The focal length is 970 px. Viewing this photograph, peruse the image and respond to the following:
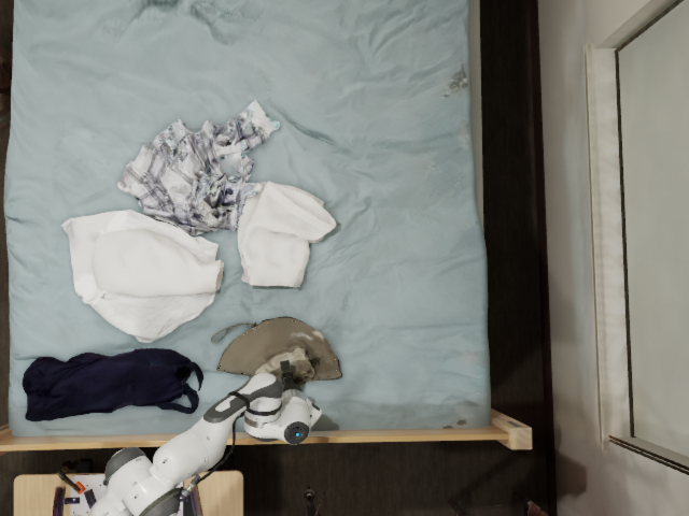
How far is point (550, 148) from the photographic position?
11.989 feet

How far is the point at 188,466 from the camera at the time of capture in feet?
7.737

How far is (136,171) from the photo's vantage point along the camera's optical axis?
2.936 meters

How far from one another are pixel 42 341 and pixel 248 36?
1.123m

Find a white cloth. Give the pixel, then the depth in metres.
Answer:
(144, 290), 2.884 metres

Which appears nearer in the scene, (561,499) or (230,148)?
(230,148)

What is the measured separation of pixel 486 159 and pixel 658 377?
4.307 ft

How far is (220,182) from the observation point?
2953mm

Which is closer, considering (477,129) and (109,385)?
(109,385)

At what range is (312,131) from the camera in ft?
9.874

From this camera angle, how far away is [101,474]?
2965 millimetres

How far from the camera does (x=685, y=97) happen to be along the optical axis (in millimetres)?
2576

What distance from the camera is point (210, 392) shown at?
2939 millimetres

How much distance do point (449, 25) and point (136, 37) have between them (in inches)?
38.56

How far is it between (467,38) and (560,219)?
82.8 cm

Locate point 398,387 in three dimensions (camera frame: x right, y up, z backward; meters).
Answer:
(0.165, -0.394, -2.941)

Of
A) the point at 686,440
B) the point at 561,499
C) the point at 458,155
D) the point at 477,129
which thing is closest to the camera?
the point at 686,440

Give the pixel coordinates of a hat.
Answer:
[272, 339]

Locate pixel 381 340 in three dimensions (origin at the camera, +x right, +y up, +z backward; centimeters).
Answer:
(11.4, -25.3, -297.2)
